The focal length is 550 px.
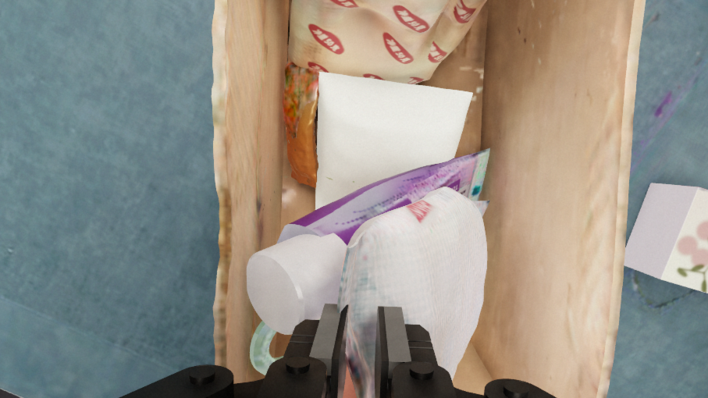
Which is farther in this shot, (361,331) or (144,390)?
(361,331)

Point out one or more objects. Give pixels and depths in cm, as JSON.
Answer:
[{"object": "orange snack", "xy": [295, 100], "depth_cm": 29.9}]

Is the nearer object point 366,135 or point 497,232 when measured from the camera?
point 366,135

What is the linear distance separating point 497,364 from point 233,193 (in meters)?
0.184

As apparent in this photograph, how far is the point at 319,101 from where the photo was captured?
292 millimetres

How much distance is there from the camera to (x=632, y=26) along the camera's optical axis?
0.575 feet

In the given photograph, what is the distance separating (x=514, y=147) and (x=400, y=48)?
7.7 cm

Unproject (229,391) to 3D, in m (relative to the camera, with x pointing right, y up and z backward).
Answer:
(-0.024, -0.037, -0.107)

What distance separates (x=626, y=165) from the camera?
183mm

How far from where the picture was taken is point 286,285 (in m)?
0.204

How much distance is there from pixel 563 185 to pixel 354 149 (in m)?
0.105

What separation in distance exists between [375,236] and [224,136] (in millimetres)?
59

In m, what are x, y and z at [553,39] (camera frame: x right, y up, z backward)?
(0.084, 0.068, -0.235)

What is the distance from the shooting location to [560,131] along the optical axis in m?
0.229

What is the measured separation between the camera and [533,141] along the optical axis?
0.256 meters

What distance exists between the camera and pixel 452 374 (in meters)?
0.229

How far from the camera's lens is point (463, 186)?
1.019ft
